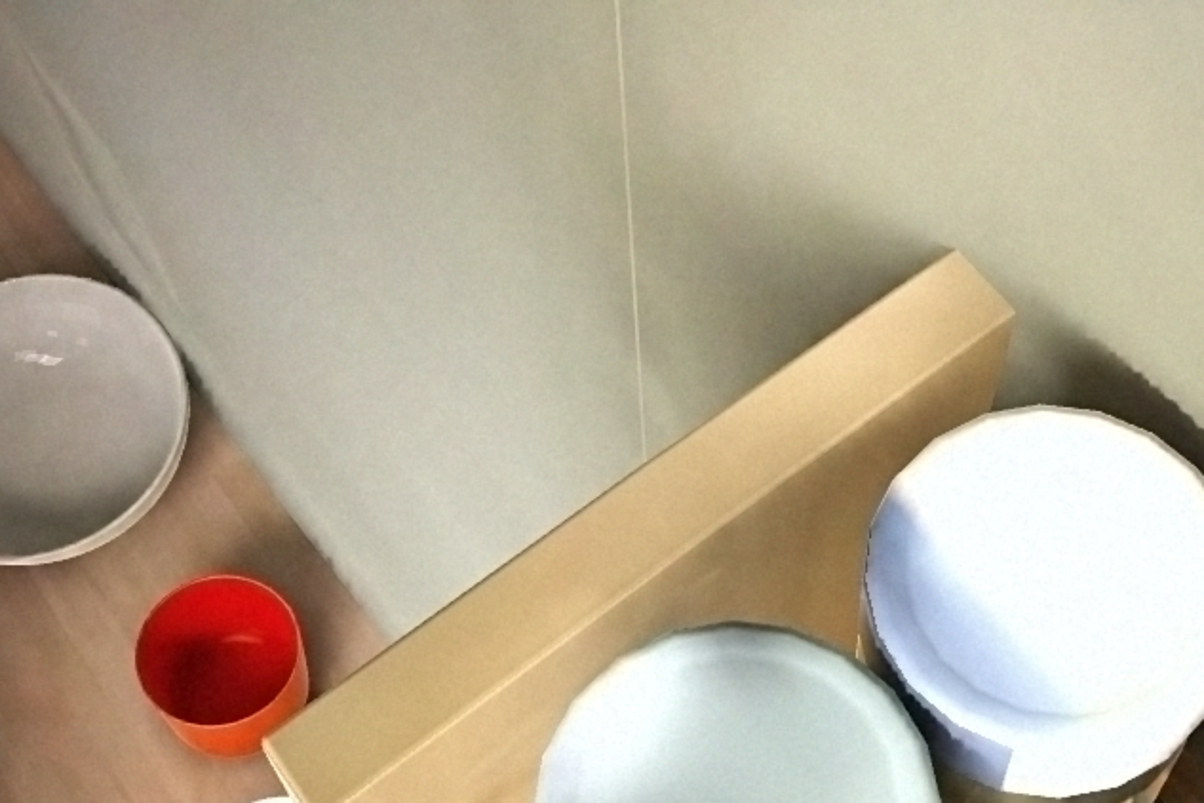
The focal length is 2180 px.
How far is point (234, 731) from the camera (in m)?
0.942
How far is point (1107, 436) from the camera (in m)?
0.234
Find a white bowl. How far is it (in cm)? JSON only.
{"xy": [31, 455], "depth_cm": 103.1}
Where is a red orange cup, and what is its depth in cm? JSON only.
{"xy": [204, 689], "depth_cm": 99.3}
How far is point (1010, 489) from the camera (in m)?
0.231
